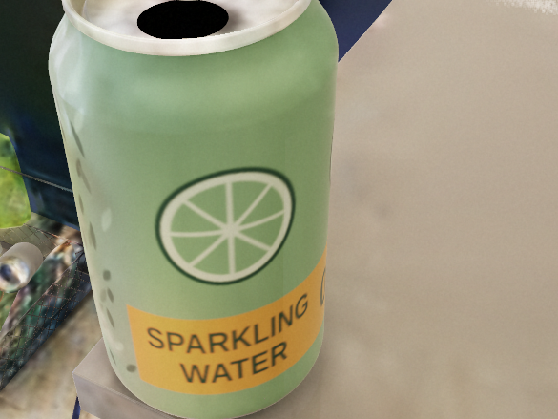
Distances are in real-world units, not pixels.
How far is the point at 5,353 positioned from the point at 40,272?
0.151 meters

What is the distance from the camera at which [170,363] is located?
215mm

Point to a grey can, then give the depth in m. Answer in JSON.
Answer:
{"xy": [29, 259], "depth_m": 1.414}

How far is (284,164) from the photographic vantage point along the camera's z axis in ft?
0.591

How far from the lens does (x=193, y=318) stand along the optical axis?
202 mm

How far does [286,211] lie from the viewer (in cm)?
19.0

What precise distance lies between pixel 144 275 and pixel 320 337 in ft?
0.224

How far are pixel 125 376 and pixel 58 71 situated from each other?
9.5 centimetres

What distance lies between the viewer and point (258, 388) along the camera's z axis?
226 mm

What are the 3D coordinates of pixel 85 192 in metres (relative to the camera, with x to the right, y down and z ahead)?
(-0.045, -0.004, 0.191)

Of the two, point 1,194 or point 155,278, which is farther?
point 1,194

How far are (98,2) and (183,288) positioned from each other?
2.66 inches

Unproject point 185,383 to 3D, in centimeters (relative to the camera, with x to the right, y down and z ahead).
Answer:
(-2.5, 4.6, 22.0)

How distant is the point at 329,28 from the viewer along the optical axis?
185mm

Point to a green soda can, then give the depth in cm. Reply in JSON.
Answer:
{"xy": [237, 205], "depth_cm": 18.1}

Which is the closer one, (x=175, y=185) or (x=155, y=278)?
(x=175, y=185)

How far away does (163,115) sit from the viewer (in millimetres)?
164

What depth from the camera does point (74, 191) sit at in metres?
0.200

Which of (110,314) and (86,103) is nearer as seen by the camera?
(86,103)
